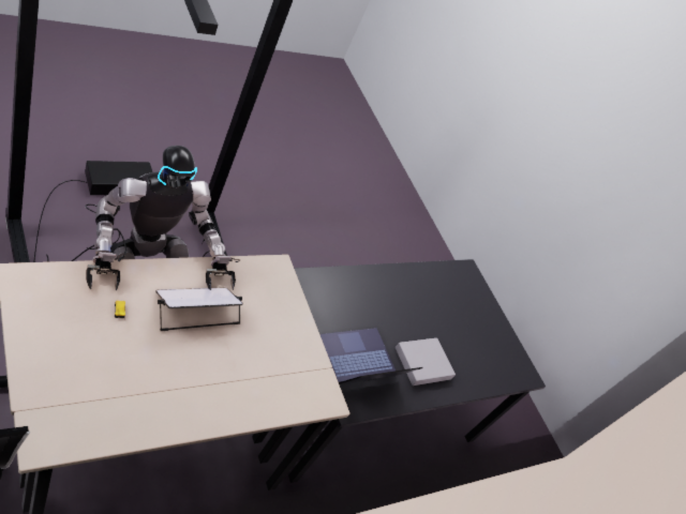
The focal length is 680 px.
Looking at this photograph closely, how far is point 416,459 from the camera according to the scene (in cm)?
352.7

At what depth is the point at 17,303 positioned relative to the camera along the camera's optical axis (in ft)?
7.781

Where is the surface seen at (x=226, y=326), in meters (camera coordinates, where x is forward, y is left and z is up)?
(2.650, 0.454, -0.270)

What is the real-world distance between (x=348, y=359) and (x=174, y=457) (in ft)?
3.004

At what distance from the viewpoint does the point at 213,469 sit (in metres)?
3.076

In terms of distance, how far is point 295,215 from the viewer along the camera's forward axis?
4.362 m

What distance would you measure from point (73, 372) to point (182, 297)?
0.480m

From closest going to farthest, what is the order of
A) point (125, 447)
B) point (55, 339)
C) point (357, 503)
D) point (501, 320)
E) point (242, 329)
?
point (125, 447)
point (55, 339)
point (242, 329)
point (357, 503)
point (501, 320)

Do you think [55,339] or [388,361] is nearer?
[55,339]

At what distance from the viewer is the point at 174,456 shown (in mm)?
3044

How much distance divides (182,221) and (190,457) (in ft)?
4.764

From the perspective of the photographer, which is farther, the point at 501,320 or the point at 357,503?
the point at 501,320

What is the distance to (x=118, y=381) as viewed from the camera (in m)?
2.329

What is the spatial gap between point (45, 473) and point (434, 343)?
1711 millimetres

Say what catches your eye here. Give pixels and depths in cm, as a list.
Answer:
- white box [408,351]: 303.9 cm
- whiteboard [205,300]: 257.9 cm

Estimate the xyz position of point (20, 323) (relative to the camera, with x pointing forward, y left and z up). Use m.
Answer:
(2.328, 1.104, -0.230)

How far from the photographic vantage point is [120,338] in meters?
2.437

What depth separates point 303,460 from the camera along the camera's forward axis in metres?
3.046
